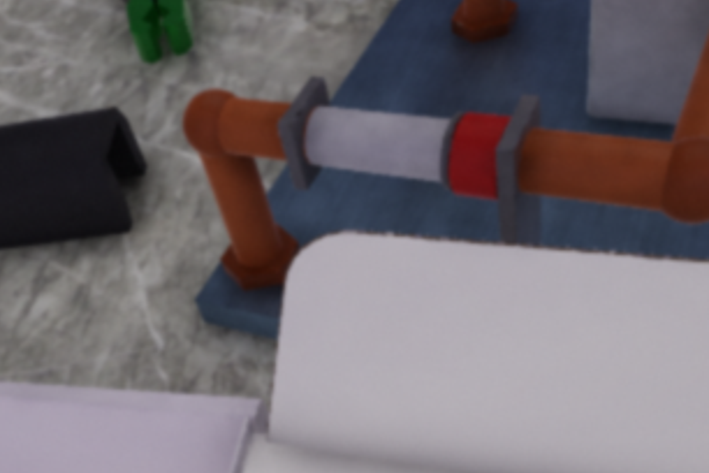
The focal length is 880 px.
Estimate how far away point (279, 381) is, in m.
0.19
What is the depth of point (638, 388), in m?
0.16
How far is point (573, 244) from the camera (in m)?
0.28
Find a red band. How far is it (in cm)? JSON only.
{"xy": [473, 168], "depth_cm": 21.7}
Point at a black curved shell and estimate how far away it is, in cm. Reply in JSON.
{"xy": [52, 186], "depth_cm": 33.6}
